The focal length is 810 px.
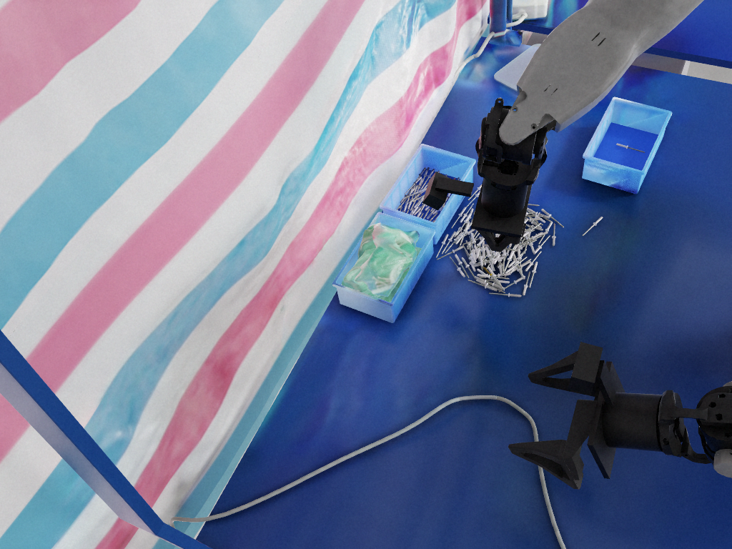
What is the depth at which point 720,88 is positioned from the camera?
53.73 inches

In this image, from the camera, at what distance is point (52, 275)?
72.7 centimetres

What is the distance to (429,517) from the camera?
0.97m

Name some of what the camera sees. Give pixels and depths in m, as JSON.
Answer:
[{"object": "green packet", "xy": [409, 253], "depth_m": 1.156}, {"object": "blue bin", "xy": [649, 120], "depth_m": 1.301}, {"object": "cable", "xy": [259, 500], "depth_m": 0.998}]

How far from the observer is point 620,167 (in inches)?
47.82

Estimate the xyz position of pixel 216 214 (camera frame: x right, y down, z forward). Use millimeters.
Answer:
(-169, -69, 919)

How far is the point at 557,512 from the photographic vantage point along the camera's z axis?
0.96m

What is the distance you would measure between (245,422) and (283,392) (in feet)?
0.32

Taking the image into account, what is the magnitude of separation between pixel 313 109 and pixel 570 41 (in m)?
0.33

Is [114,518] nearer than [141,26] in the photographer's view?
No

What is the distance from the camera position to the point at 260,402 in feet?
3.89

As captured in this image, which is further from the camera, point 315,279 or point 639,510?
point 315,279

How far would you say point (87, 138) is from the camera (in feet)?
2.32

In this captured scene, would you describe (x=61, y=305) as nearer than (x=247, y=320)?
Yes

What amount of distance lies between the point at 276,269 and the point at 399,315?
188 millimetres

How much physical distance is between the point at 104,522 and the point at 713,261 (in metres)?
0.88

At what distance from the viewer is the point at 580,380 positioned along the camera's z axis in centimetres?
77.3

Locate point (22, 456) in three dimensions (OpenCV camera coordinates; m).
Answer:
(-0.329, 0.174, 0.774)
